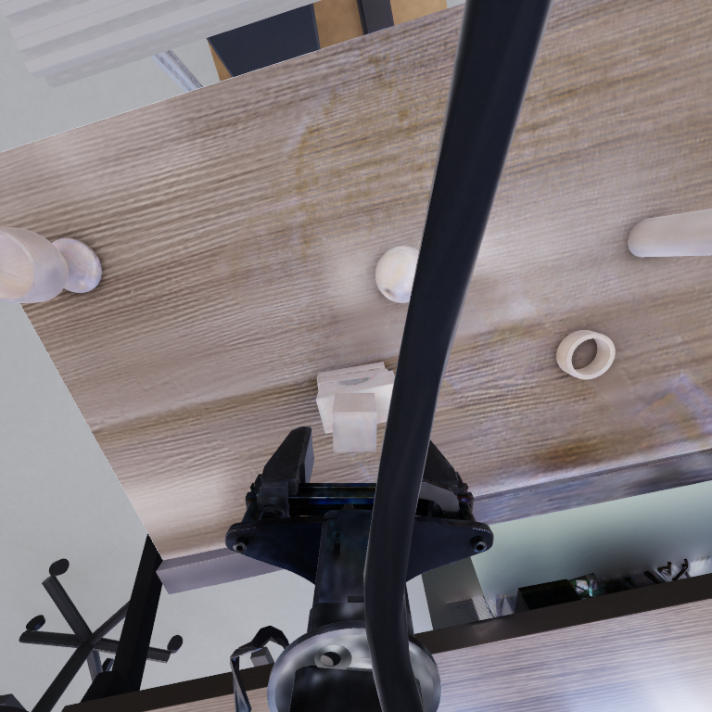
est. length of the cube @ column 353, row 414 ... 41 mm.
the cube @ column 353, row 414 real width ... 29 mm.
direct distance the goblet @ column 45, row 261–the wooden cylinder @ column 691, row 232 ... 432 mm.
